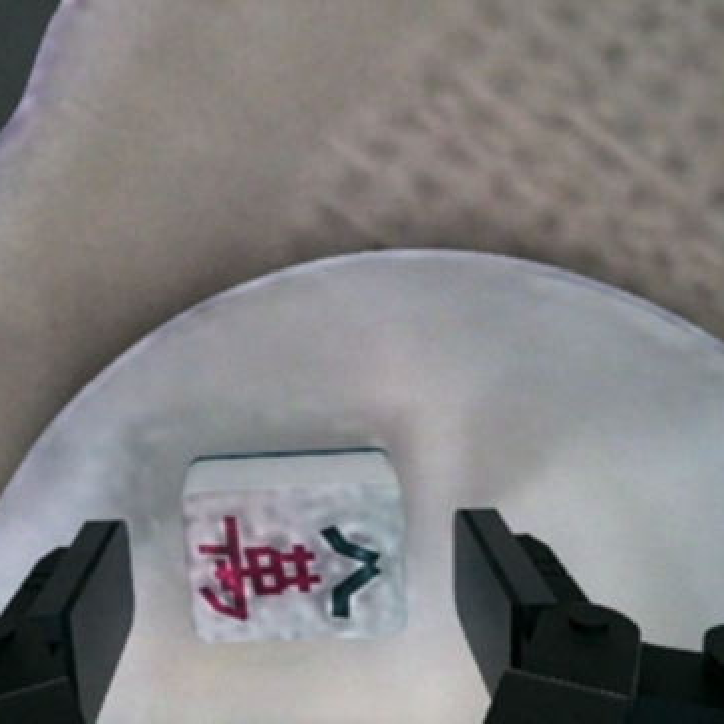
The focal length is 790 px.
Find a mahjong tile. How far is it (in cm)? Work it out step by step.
Position in the image: (276, 570)
Endpoints: (185, 550), (404, 541)
Size in the image = √((404 - 185)² + (550 - 541)²) = 219 px
Actual size ≈ 4.2 cm
Distance = focal length × actual size / size in the image = 790 × 4.2 / 219 = 15.2 cm
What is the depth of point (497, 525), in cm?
13.4
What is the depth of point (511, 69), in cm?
15.3
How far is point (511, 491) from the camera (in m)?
0.166
